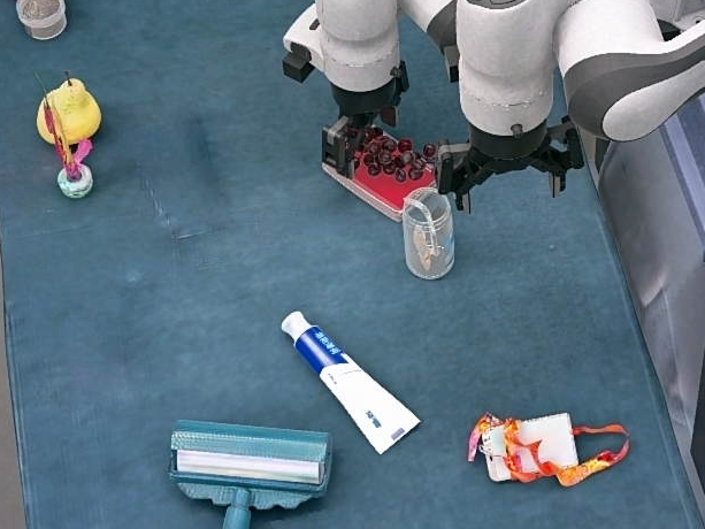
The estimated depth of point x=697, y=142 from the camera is 8.2 feet.
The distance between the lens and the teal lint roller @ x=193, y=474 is 7.3 feet.
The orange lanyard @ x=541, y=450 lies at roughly 7.3 feet from the camera.
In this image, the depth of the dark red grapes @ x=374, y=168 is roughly 8.0 feet.
